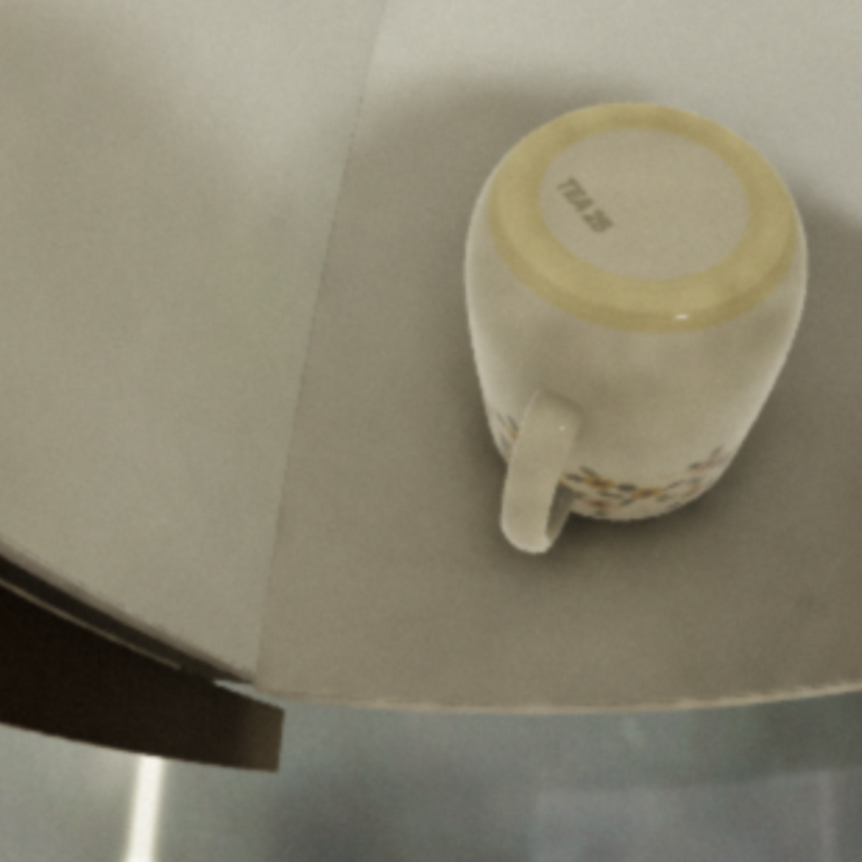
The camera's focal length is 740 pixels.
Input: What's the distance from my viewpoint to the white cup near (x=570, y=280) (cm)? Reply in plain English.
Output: In this image, the depth of the white cup near (x=570, y=280) is roughly 10.6 cm.
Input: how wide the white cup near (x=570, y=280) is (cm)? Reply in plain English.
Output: Measured across, the white cup near (x=570, y=280) comes to 5.8 cm.
